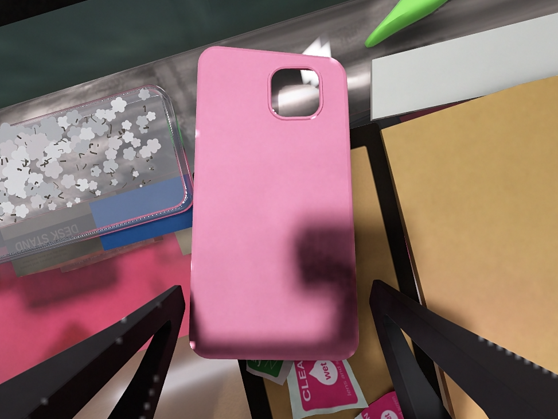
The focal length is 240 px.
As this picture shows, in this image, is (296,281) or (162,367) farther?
(296,281)

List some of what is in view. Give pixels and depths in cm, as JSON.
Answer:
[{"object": "clear floral phone case", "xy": [116, 152], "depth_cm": 12.1}, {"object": "pink phone case", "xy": [297, 260], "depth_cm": 11.5}]

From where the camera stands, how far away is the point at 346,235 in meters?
0.116

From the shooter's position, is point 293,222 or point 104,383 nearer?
point 104,383

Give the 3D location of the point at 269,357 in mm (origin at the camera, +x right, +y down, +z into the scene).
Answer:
(-5, 70, 113)

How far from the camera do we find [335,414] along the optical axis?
12.6 centimetres

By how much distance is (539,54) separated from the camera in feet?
0.443

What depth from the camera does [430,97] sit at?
134 mm

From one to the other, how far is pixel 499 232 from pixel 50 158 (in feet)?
0.765

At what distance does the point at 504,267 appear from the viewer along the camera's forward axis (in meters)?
0.124

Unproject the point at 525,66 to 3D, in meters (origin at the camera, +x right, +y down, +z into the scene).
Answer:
(0.139, -0.081, 0.135)

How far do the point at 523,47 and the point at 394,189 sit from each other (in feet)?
0.364

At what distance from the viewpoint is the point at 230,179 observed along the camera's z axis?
11.7 cm

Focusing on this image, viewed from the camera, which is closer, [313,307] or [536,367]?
[536,367]

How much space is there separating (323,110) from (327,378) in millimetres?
139

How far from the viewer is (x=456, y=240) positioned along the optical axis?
125 mm

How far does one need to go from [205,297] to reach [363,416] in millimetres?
105

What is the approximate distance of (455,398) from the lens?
0.407 ft
